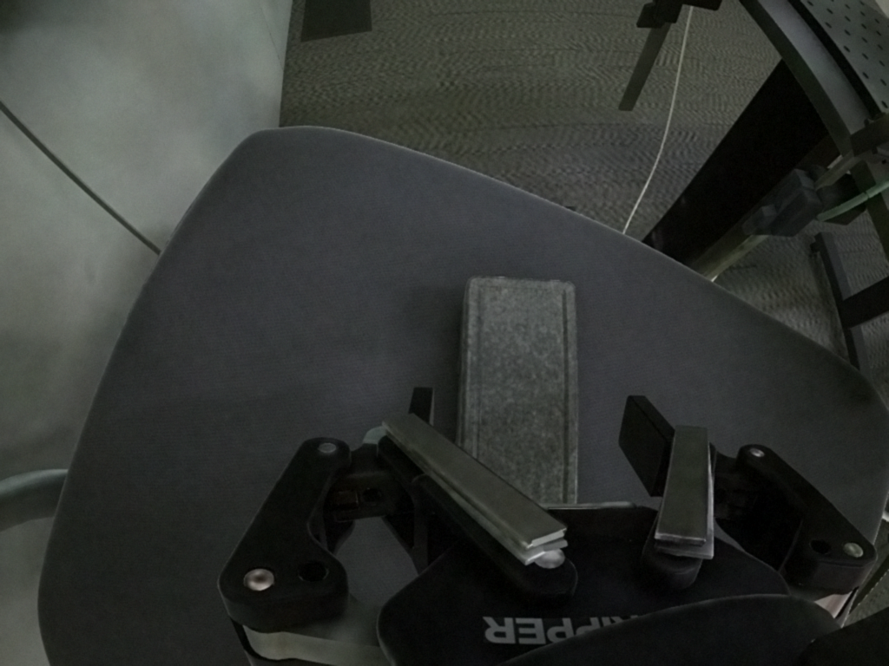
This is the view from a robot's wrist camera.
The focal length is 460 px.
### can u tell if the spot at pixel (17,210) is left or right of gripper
Left.

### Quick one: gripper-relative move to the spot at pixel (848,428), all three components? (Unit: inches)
8.4 inches right / 1.4 inches down / 0.9 inches forward.

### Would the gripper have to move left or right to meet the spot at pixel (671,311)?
Right.

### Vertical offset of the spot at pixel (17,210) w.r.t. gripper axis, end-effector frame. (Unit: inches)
4.1 inches up.

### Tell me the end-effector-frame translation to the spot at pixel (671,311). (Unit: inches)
3.6 inches right / 0.9 inches up / 2.7 inches forward.

